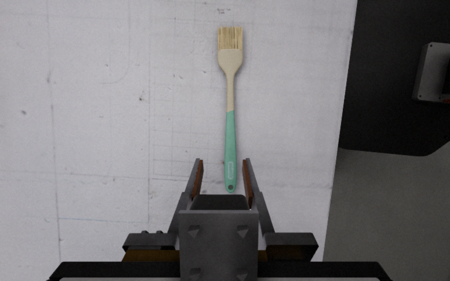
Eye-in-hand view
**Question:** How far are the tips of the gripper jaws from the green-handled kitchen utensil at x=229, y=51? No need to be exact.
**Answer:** Approx. 0.13 m

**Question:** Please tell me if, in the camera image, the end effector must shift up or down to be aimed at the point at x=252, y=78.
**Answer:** Up

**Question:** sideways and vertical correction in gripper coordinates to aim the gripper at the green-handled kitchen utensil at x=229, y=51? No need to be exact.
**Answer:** 0.01 m right, then 0.10 m up

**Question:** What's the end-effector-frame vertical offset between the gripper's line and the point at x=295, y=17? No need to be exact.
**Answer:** 0.13 m up

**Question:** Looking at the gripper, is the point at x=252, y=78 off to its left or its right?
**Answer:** Right

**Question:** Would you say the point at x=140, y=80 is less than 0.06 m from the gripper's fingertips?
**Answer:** No

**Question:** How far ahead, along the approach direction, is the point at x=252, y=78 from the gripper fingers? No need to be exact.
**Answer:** Approx. 0.08 m

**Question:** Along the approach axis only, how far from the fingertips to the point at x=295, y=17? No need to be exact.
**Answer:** Approx. 0.11 m

